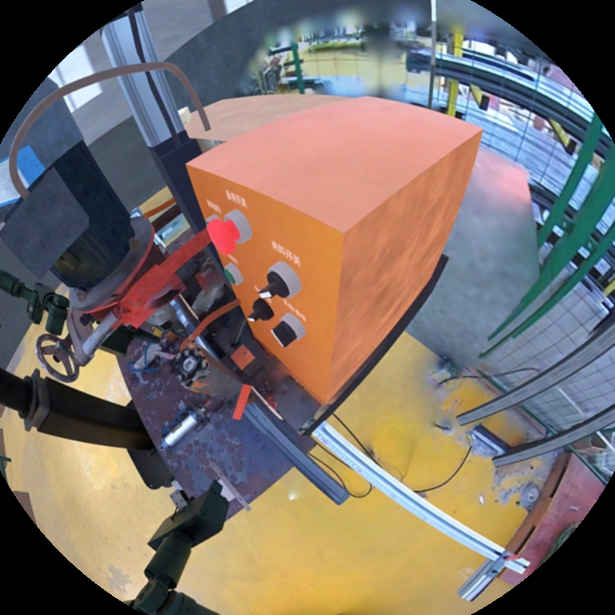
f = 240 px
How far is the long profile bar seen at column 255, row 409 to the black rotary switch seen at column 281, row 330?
14 inches
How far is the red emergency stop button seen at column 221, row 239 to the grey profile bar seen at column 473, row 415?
52 inches
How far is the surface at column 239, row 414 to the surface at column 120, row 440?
30 inches
